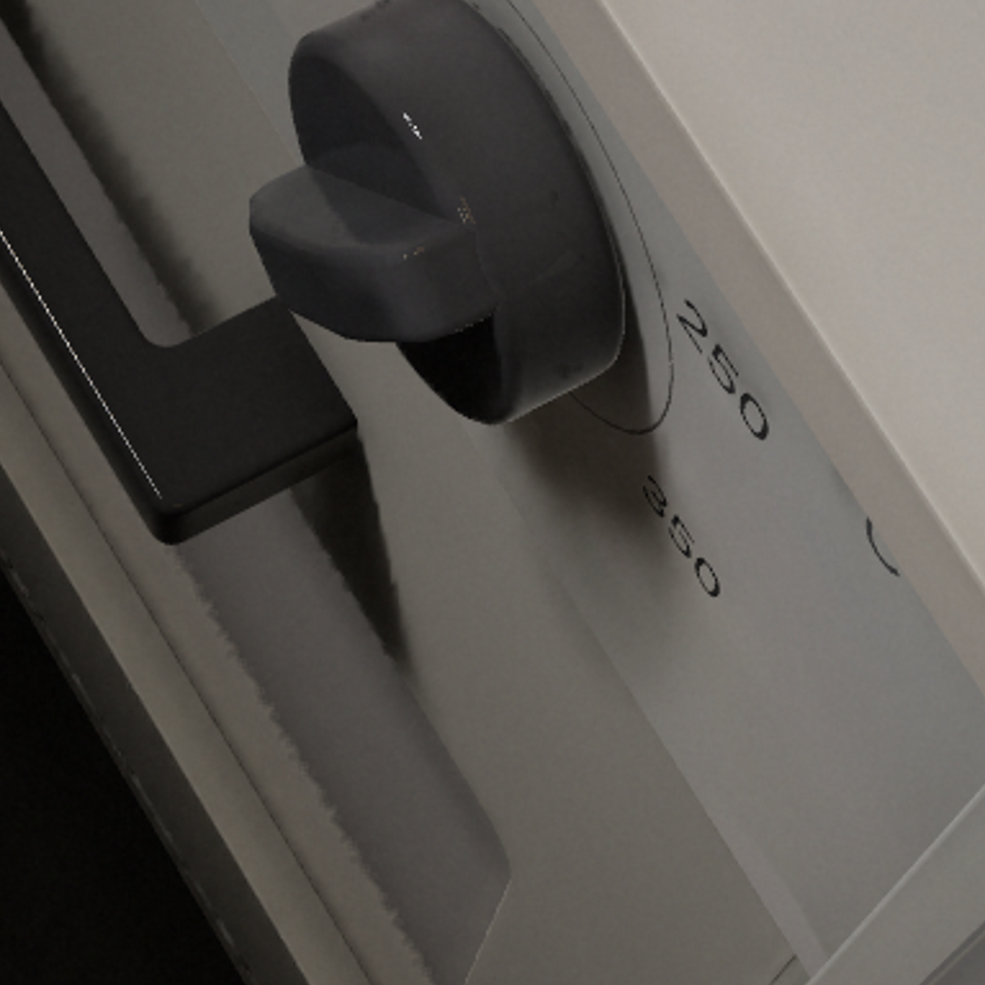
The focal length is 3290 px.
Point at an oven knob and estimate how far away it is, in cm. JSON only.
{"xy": [464, 253], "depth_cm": 28.3}
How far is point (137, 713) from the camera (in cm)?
66.7
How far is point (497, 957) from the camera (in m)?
0.481
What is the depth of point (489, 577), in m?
0.385
